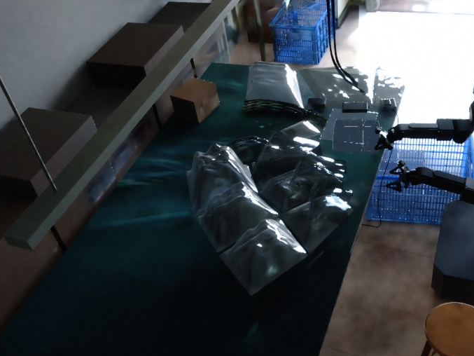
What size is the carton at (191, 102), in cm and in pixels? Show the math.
Actual span ≈ 34.4 cm
Edges: (175, 116), (215, 83)
Span in the image = √((215 − 175)² + (116 − 83)²) = 52 px
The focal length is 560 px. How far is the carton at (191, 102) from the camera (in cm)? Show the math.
Distance = focal length × actual span ÷ span in the image = 560 × 34.4 ÷ 52 = 370.5 cm
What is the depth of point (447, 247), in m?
3.19
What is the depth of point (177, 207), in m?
3.04
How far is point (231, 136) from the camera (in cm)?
343.9
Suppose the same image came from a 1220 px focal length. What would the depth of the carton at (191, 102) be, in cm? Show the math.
Distance = focal length × actual span ÷ span in the image = 1220 × 34.4 ÷ 52 = 807.1 cm
